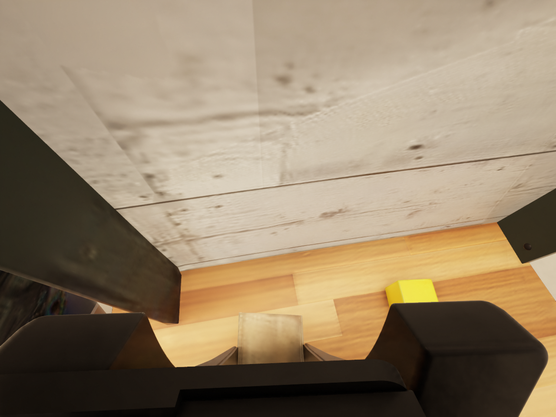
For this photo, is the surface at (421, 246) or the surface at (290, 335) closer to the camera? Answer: surface at (290, 335)
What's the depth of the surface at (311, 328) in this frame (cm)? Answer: 22.6
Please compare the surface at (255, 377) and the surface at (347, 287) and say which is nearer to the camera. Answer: surface at (255, 377)
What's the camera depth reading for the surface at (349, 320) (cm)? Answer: 23.0
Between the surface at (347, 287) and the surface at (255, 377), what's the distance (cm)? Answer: 22.5
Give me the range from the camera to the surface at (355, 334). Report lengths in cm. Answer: 22.5
